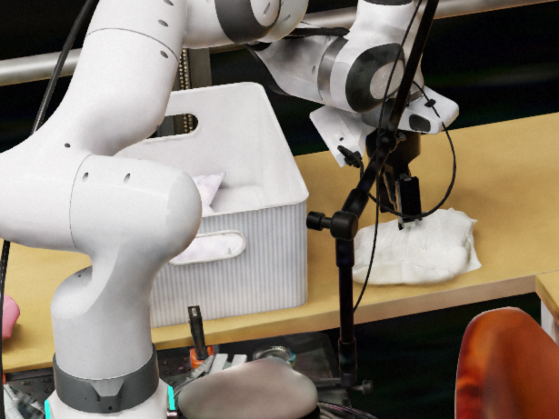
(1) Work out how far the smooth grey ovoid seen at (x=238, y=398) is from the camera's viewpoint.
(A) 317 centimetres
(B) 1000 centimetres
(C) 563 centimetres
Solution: (A)
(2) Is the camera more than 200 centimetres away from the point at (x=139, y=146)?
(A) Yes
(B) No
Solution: (A)
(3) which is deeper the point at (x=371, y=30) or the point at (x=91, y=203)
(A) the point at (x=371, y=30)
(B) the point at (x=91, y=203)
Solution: (A)
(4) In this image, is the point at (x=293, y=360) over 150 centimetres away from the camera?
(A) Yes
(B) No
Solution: (A)
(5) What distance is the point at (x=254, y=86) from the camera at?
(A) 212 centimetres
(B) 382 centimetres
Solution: (B)
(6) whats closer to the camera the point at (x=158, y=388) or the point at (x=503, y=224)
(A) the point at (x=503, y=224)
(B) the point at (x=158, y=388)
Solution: (B)
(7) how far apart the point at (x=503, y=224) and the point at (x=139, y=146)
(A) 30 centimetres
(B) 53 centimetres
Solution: (B)
